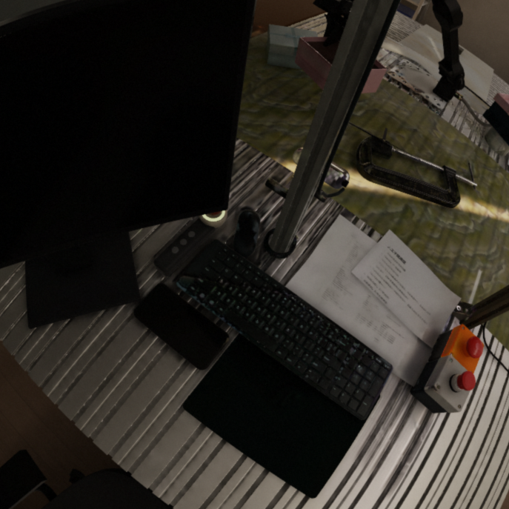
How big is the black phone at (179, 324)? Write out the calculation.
Physical span ≈ 15.1 cm
Opposite edges: (145, 297), (217, 355)
Span in pixels = √((217 − 145)² + (355 − 297)²) = 92 px
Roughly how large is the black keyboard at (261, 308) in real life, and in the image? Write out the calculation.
Physical span ≈ 38.2 cm
Opposite edges: (194, 260), (379, 394)
Span in pixels = √((379 − 194)² + (394 − 260)²) = 228 px
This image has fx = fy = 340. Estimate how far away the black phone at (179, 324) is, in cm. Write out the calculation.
Depth = focal length × physical span / span in pixels = 340 × 15.1 / 92 = 55.8 cm
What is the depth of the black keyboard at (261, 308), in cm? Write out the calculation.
Depth = focal length × physical span / span in pixels = 340 × 38.2 / 228 = 57.0 cm
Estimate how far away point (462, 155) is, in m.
0.788
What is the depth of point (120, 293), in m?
0.529
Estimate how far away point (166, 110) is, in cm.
28.2
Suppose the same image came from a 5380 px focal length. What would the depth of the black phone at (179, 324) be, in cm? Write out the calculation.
Depth = focal length × physical span / span in pixels = 5380 × 15.1 / 92 = 883.0 cm
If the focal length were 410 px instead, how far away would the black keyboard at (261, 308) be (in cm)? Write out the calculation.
Depth = focal length × physical span / span in pixels = 410 × 38.2 / 228 = 68.7 cm
